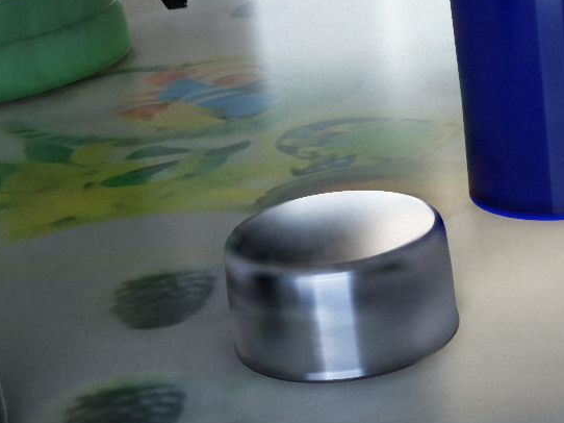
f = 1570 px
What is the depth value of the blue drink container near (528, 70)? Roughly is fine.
21 in
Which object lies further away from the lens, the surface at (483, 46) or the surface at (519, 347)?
The surface at (483, 46)
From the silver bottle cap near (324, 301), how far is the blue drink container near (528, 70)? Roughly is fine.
5 in
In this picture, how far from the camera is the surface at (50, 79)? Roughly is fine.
32 in
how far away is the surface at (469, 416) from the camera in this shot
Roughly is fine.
17 in
